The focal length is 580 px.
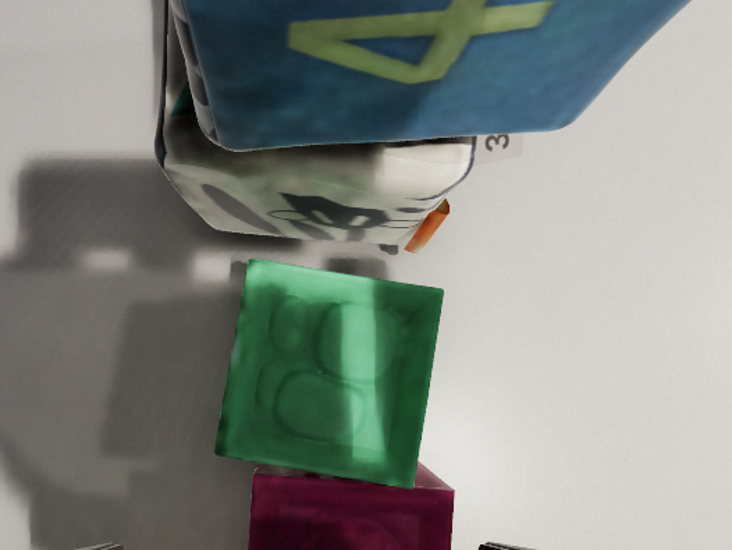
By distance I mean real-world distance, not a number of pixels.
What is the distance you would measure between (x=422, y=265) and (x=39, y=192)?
0.146 meters

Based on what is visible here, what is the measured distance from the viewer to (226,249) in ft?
0.689

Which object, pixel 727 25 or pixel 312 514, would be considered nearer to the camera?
pixel 312 514

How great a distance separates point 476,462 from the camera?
0.676 ft

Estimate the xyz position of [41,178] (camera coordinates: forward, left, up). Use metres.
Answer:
(0.207, 0.124, 0.036)

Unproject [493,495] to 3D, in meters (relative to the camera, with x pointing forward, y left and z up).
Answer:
(0.205, -0.043, -0.078)

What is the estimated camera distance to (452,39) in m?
0.097

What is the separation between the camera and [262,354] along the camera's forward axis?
0.155 metres

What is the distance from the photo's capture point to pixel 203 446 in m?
0.197

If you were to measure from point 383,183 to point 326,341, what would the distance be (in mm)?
45

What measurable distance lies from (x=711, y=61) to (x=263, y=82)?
0.199 meters

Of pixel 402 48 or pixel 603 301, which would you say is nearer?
pixel 402 48

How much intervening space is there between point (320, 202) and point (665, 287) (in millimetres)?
134

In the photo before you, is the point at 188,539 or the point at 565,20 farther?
the point at 188,539

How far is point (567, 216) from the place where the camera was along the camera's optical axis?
0.224 metres

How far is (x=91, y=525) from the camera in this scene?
188mm

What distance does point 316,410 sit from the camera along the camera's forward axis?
152 mm

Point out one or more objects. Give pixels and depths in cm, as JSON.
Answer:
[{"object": "green block", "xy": [365, 394], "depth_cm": 15.6}]
